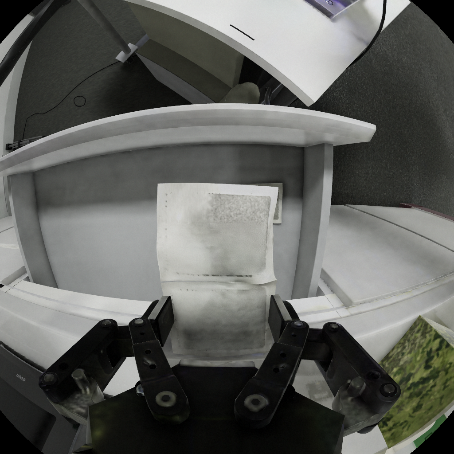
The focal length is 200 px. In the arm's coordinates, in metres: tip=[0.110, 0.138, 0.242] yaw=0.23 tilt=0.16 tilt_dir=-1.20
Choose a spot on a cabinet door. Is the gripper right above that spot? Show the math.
Cabinet door: pixel (378, 262)
Spot straight below the gripper: (221, 231)
Error right in the image ≈ 0.292 m
Error up in the image ≈ -0.054 m
Image right, in the arm's axes = (cos(yaw), sin(yaw)) = (cos(0.23), sin(0.23)) = (0.974, 0.228)
Image up, in the arm's axes = (-sin(yaw), cos(yaw)) = (-0.228, 0.974)
Move = error right × image right + error up × image up = 0.292 × (0.974, 0.228) + (-0.054) × (-0.228, 0.974) = (0.297, 0.014) m
New position = tip + move = (0.110, 0.138) + (0.297, 0.014) = (0.407, 0.152) m
Length of the move = √(0.297² + 0.014²) = 0.297 m
Lined up (within 0.02 m)? 0.297 ≥ 0.02, so no
